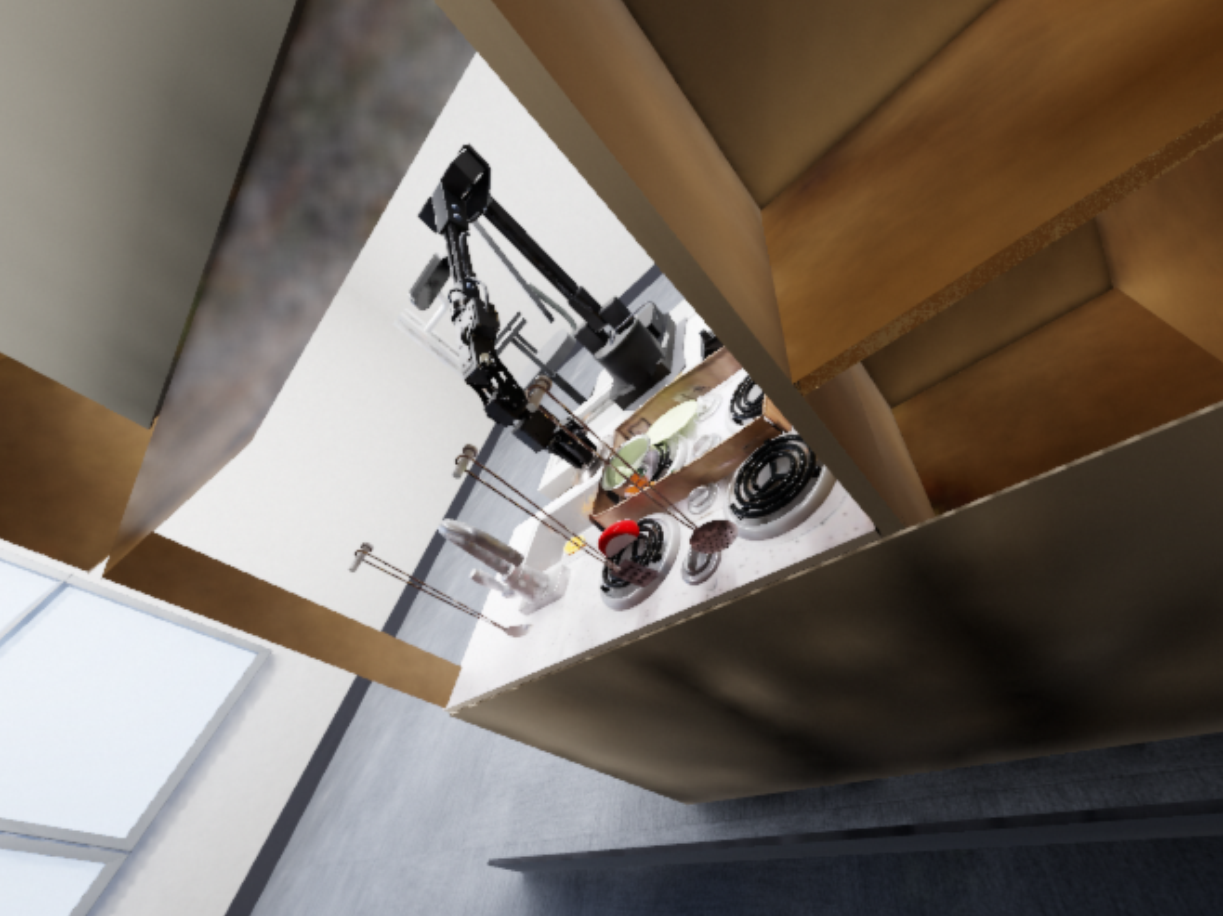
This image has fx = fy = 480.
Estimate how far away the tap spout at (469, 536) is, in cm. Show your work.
Physical span ≈ 9.9 cm
Edge pixels: (444, 520), (515, 566)
Apparent span = √((515 - 444)² + (566 - 520)²) = 85 px
Distance from the camera = focal length · physical span / apparent span = 480 · 9.9 / 85 = 55.9 cm
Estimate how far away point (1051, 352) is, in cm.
56.2
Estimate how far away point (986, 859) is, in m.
0.643
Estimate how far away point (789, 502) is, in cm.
43.0
